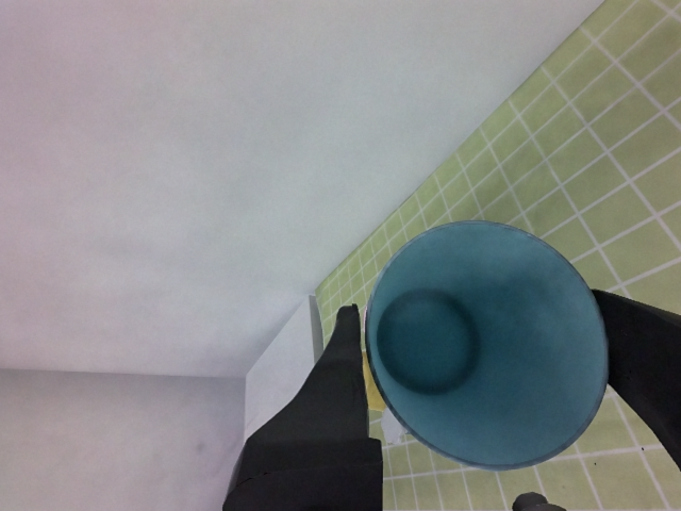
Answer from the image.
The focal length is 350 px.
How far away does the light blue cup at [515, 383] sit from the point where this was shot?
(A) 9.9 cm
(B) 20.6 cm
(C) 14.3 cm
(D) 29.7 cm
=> C
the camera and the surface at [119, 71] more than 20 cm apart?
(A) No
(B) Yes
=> B
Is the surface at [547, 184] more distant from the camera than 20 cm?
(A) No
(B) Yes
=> B
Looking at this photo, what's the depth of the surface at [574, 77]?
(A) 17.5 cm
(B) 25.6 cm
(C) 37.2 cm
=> C
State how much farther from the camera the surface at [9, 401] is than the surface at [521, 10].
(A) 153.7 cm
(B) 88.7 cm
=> B
